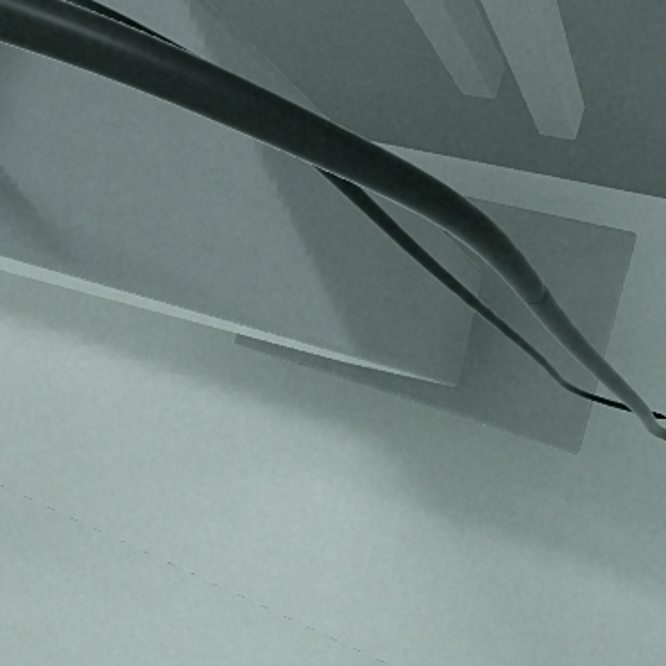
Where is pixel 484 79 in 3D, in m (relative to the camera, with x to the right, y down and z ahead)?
(0.157, -0.264, 0.741)

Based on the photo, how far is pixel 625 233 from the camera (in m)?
0.701

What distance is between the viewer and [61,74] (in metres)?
0.249

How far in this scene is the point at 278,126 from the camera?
0.441ft

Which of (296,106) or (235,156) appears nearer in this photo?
(296,106)

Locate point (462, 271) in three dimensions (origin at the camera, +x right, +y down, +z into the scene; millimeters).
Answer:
(124, -59, 692)

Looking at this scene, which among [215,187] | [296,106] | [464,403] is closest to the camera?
[296,106]

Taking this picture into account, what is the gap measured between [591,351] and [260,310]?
0.167 m

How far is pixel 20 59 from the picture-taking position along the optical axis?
235 millimetres

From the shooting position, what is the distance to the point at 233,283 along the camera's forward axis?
0.362m

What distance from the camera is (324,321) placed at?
45.5 centimetres

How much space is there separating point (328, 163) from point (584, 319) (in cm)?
61.6

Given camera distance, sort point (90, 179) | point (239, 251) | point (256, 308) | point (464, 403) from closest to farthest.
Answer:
point (90, 179) → point (239, 251) → point (256, 308) → point (464, 403)

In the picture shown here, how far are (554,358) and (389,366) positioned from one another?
0.225 metres

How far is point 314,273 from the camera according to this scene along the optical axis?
1.412ft

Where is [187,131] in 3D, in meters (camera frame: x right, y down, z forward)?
(-0.059, -0.083, 0.308)

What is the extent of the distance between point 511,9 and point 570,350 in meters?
0.330

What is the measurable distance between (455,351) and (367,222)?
0.273m

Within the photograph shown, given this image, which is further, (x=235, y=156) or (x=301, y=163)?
(x=301, y=163)

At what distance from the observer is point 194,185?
32.0cm

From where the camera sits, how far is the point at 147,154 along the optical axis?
292 millimetres

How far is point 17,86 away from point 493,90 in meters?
0.627

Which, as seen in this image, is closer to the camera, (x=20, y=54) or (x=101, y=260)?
(x=20, y=54)
